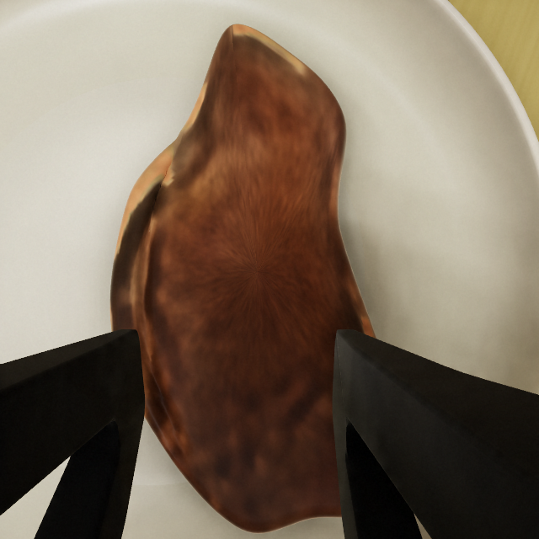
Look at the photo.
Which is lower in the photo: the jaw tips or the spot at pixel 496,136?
the jaw tips

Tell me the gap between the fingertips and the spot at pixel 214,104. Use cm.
9.7

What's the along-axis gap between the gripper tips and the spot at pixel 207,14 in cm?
13.0

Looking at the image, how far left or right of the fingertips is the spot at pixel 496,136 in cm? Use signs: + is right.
+6.7

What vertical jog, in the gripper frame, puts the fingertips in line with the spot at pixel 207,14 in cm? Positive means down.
-5.2

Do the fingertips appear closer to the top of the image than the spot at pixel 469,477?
yes

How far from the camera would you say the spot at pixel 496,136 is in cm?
15.9

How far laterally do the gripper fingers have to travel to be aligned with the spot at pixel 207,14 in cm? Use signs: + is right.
-1.5

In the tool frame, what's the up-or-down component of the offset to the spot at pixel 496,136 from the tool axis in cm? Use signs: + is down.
-2.0

